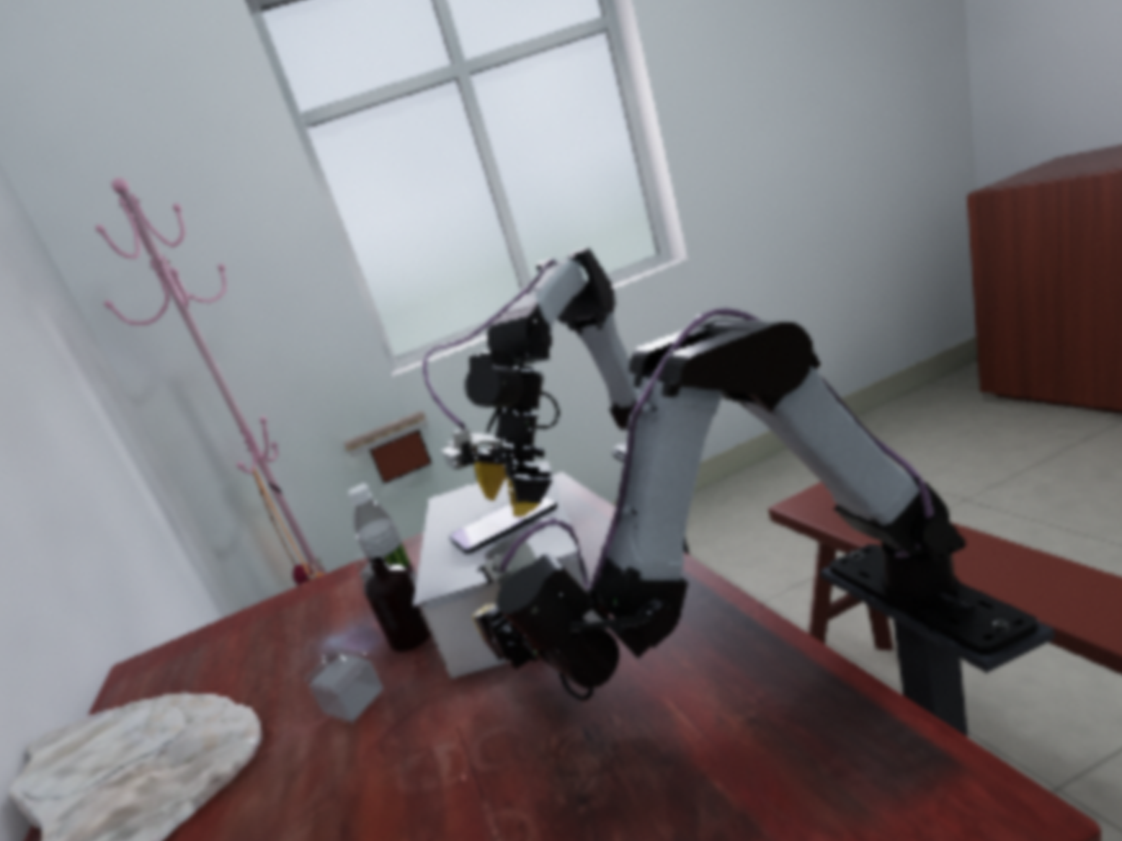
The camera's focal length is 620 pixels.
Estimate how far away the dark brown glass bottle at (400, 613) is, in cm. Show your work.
Real size ≈ 14.9 cm
Edges: (374, 557), (416, 647)
Size in pixels = √((416 - 374)² + (647 - 557)²) = 99 px
Depth = focal length · real size / size in pixels = 620 · 14.9 / 99 = 93.3 cm
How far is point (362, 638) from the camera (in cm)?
101.8
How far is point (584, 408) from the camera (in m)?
2.492
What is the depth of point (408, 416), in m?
2.282
